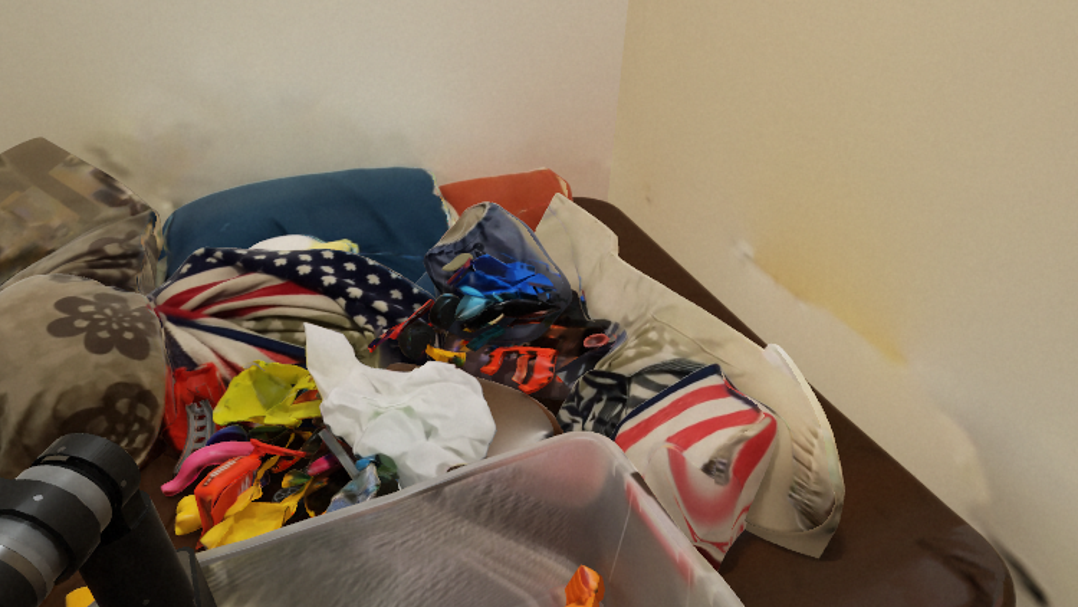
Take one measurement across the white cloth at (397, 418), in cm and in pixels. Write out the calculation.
True size ≈ 20.2 cm
Edge pixels: (320, 396), (489, 445)
Size in pixels = √((489 − 320)² + (445 − 396)²) = 176 px
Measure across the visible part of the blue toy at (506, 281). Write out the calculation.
True size ≈ 15.5 cm
Edge pixels: (444, 267), (550, 291)
Size in pixels = √((550 − 444)² + (291 − 267)²) = 109 px
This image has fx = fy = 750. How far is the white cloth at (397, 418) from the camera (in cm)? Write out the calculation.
Distance = focal length × true size / size in pixels = 750 × 20.2 / 176 = 86.1 cm
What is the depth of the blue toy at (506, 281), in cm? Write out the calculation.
Distance = focal length × true size / size in pixels = 750 × 15.5 / 109 = 106.7 cm
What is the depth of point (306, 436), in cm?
94.7
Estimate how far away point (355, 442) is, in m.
0.832
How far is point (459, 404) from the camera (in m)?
0.859
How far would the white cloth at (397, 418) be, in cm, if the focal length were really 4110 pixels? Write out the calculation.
Distance = focal length × true size / size in pixels = 4110 × 20.2 / 176 = 471.7 cm
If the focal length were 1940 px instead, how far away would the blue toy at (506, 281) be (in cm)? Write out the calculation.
Distance = focal length × true size / size in pixels = 1940 × 15.5 / 109 = 275.9 cm
